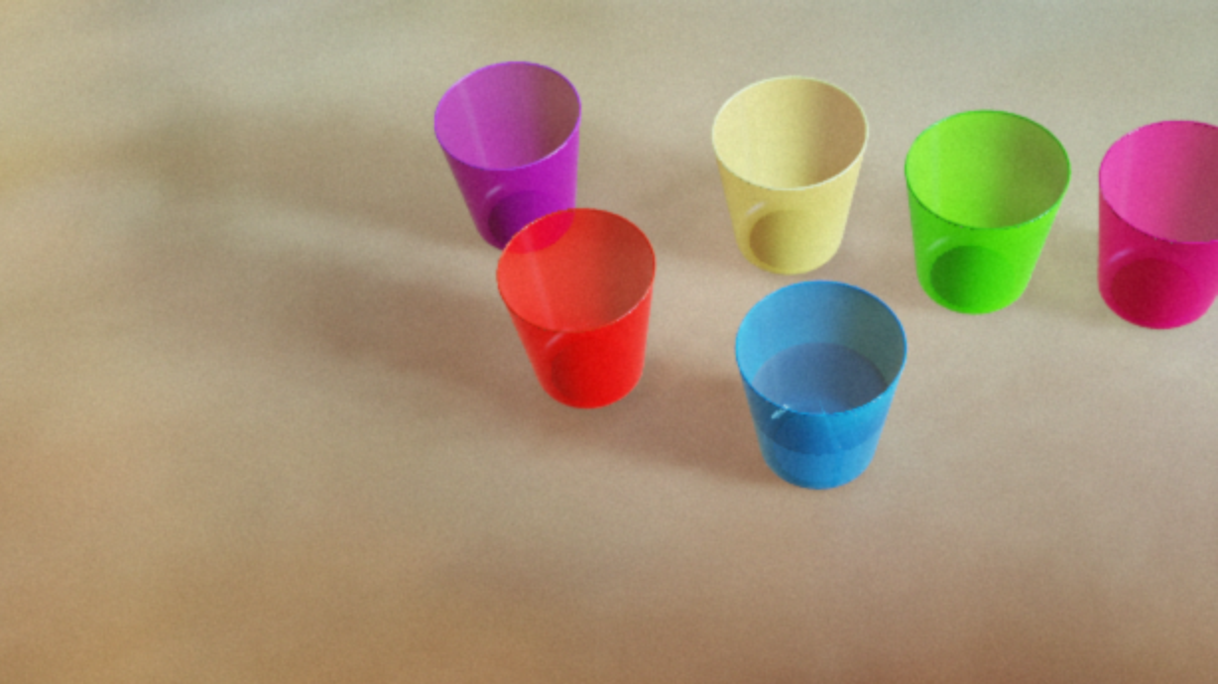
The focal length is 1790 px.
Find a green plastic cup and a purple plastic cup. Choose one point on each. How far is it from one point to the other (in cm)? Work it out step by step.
Green plastic cup: pixel (988, 175), depth ≈ 91.1 cm
Purple plastic cup: pixel (496, 143), depth ≈ 98.8 cm
Difference across the image ≈ 25.1 cm
Depth difference = 98.8 - 91.1 = 7.7 cm
Total distance = √(difference across the image² + depth difference²) = √(25.1² + 7.7²) = 26.3 cm
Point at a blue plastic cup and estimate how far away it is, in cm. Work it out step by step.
Position in the image: (804, 399)
Opposite edges: (777, 475), (843, 283)
Apparent span = √((843 - 777)² + (475 - 283)²) = 203 px
Physical span ≈ 9.7 cm
Depth = focal length · physical span / apparent span = 1790 · 9.7 / 203 = 85.5 cm
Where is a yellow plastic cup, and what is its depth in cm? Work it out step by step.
Position in the image: (776, 199)
Opposite edges: (755, 265), (804, 77)
Apparent span = √((804 - 755)² + (265 - 77)²) = 194 px
Physical span ≈ 10.0 cm
Depth = focal length · physical span / apparent span = 1790 · 10.0 / 194 = 92.3 cm
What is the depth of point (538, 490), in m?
0.896
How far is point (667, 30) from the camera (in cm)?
106.4
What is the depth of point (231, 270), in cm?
100.9
